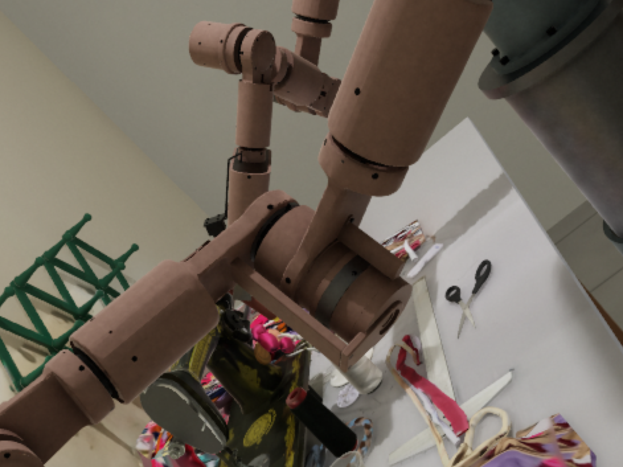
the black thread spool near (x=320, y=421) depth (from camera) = 109.4 cm
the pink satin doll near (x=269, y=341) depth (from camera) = 133.2 cm
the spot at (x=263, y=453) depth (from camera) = 115.0 cm
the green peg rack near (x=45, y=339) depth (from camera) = 153.8 cm
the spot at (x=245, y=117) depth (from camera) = 100.3 cm
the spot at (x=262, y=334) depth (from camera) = 134.3 cm
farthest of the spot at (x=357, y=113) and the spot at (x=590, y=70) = the spot at (x=590, y=70)
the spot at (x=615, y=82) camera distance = 80.3 cm
